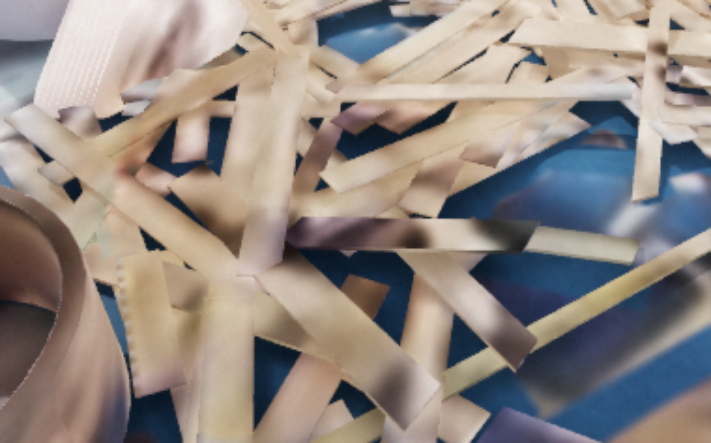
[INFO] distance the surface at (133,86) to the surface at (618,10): 120 millimetres
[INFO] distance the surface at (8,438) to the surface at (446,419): 56 millimetres
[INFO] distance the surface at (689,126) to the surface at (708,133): 5 millimetres
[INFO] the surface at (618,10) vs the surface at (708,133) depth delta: 29 millimetres
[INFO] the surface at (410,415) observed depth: 93 millimetres
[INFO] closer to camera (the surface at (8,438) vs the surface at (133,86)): the surface at (8,438)
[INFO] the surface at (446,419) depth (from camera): 97 millimetres
